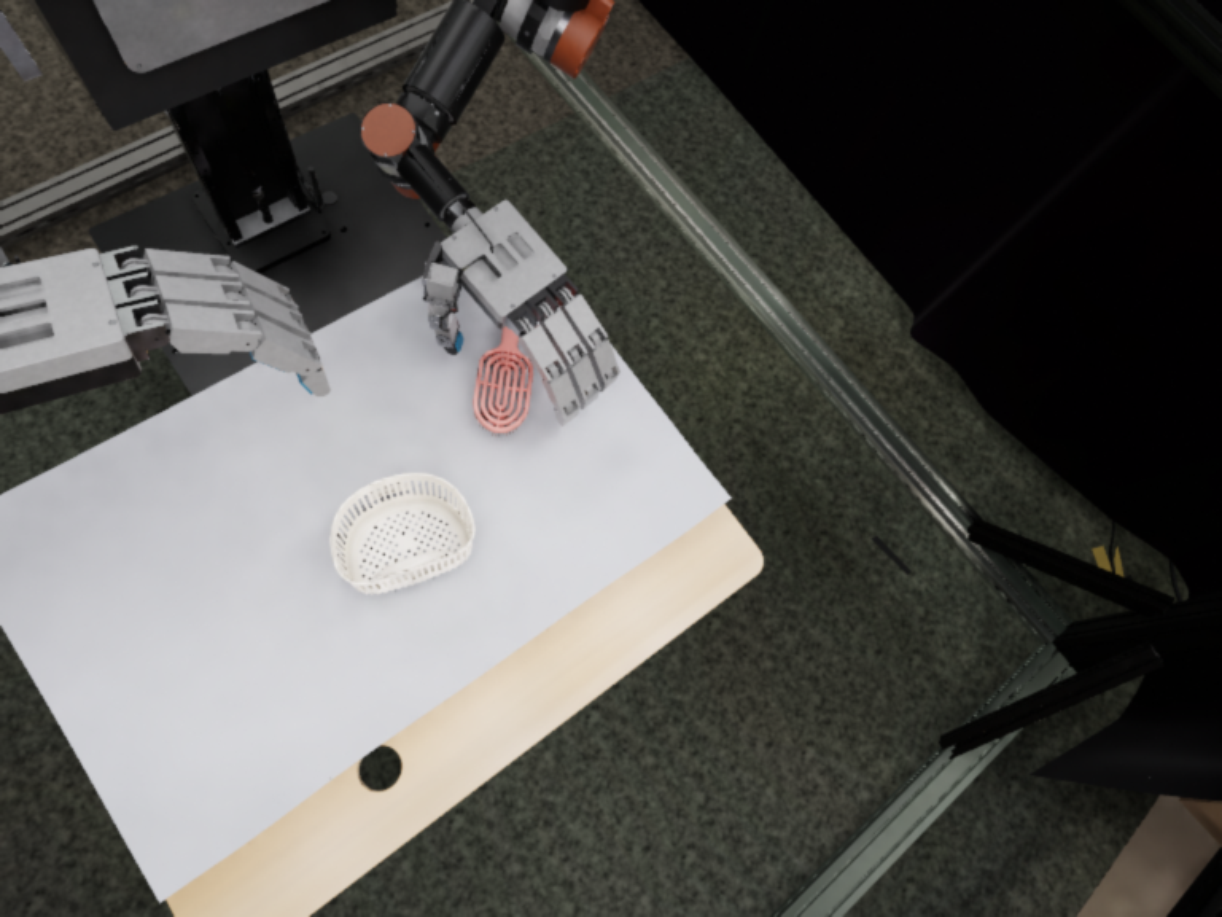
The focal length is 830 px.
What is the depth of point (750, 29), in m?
1.94
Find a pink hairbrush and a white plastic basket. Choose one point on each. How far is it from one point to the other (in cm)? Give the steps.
Pink hairbrush: at (513, 347), depth ≈ 111.7 cm
White plastic basket: at (368, 518), depth ≈ 103.4 cm
Gap in the image plane ≈ 28.1 cm
Depth gap = 111.7 − 103.4 = 8.3 cm
Distance = √(gap in the image plane² + depth gap²) = √(28.1² + 8.3²) = 29.3 cm
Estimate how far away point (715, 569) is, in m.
1.11
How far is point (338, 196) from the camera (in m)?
1.52
